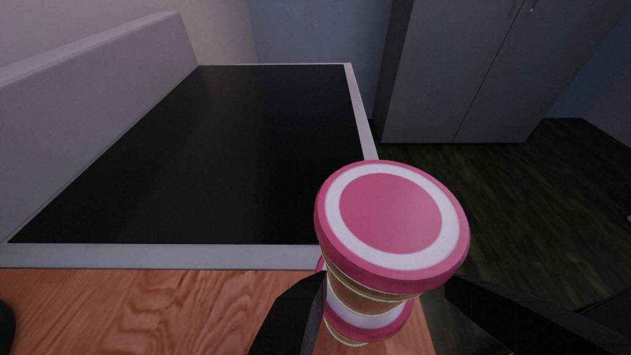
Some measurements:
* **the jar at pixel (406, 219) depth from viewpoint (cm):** 11.7
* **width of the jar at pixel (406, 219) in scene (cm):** 8.1
